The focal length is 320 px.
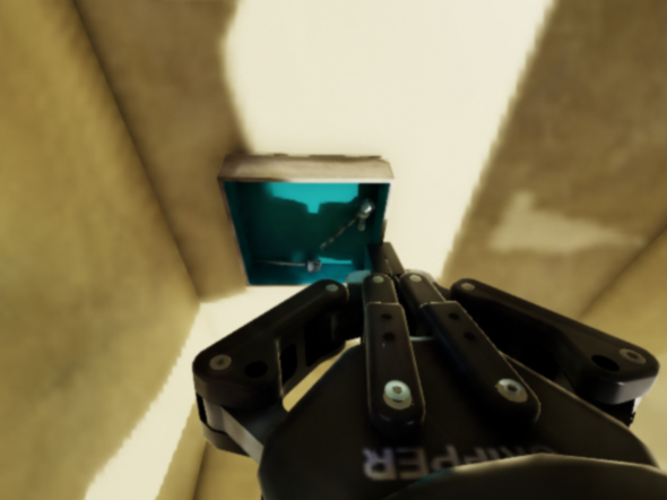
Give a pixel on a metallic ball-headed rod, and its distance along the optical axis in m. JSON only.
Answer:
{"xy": [362, 210], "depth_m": 0.152}

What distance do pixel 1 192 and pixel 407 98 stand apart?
5.17 inches

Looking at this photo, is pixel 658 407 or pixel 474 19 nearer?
pixel 474 19

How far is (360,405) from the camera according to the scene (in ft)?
0.25

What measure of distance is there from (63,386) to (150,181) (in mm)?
90

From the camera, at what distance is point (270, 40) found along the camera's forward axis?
11.3 cm

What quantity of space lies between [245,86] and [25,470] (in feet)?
0.46

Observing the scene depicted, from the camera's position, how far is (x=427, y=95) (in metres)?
0.13

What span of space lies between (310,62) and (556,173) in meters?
0.12

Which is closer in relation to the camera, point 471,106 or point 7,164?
point 7,164

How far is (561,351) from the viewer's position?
9.5cm

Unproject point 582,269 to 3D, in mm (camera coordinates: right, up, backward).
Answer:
(157, -12, -204)

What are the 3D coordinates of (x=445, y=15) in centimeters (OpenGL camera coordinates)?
(3.8, 8.0, -10.9)

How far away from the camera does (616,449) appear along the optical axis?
6.7 cm

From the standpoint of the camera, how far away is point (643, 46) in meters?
0.12

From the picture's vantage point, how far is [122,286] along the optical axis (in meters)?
0.13

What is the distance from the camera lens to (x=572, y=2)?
107 mm

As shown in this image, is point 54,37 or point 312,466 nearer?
point 312,466
